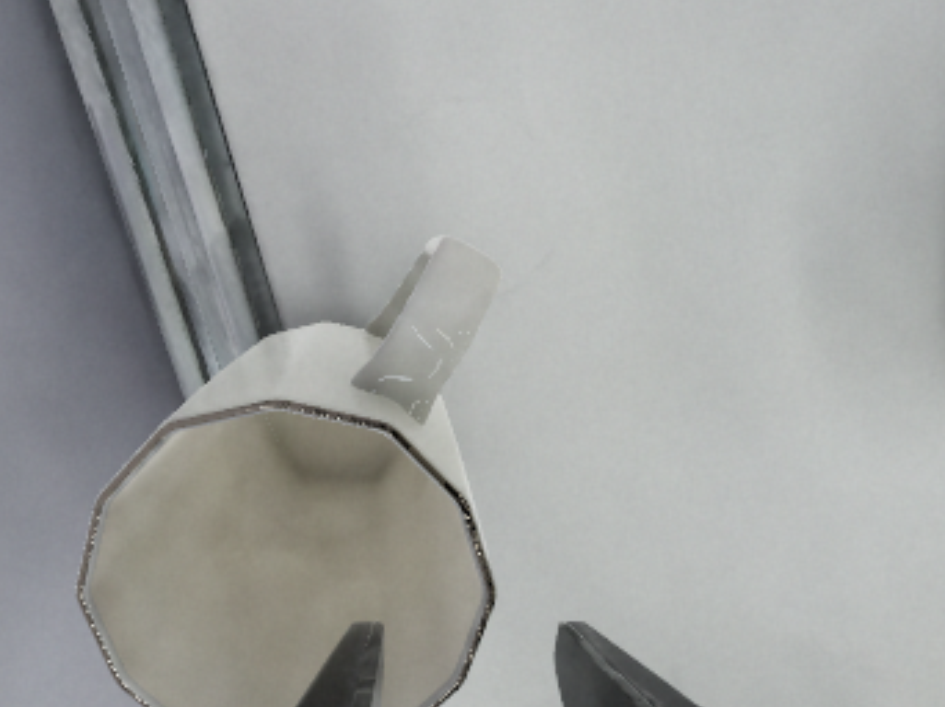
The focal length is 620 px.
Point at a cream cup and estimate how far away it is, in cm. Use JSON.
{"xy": [208, 622], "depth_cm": 15.7}
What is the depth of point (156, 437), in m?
0.12
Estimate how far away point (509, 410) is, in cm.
23.6
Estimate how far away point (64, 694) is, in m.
0.18
